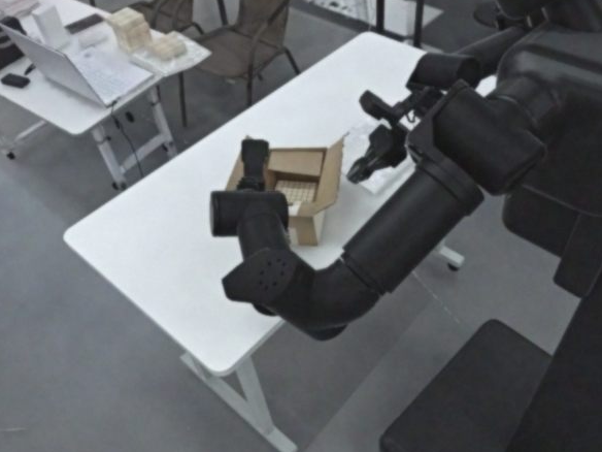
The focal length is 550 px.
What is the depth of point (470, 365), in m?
1.65
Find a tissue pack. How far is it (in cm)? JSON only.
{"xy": [11, 0], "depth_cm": 230.5}
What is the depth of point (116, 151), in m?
2.77
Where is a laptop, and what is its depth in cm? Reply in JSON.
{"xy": [100, 69], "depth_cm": 198.5}
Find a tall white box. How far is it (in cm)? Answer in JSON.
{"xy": [55, 29], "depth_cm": 207.5}
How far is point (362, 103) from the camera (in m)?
1.07
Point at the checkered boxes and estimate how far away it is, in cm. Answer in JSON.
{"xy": [133, 19], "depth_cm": 199.6}
